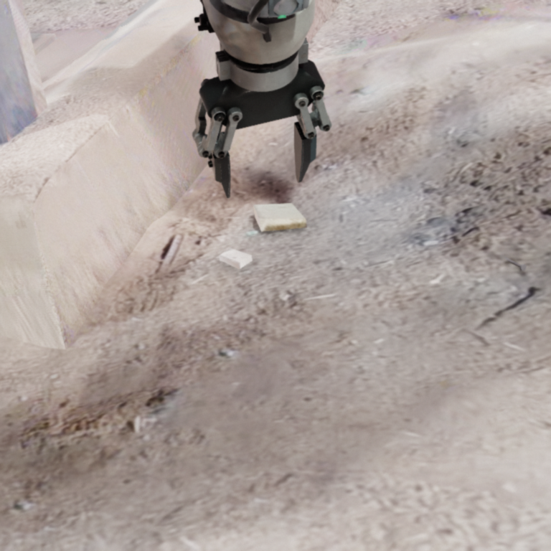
(1) Estimate the distance between the camera and the small cream square slab at <273, 212>. [centimeters] Just the number.
Solution: 108.3
(2) Check whether pixel <5, 52> lies at a greater depth than pixel <235, 3>.
Solution: yep
(3) What distance separates the small pale block at <230, 254> from the camera (centimeters)? Just the number.
Solution: 103.5
(4) What is the distance between the camera and pixel <280, 64> (centimeters)? Just the number.
Solution: 92.3
(5) What's the camera's distance to pixel <272, 67> (centimeters)? Just the number.
Solution: 92.2
(6) How far away from the viewer does pixel <216, 95> sit (centimeters)? Just the number.
Solution: 95.2
(7) Estimate, in the real 3D scene, the distance from pixel <280, 64> to the small pale block at <230, 254>. [centimeters] Just the number.
Solution: 18.0
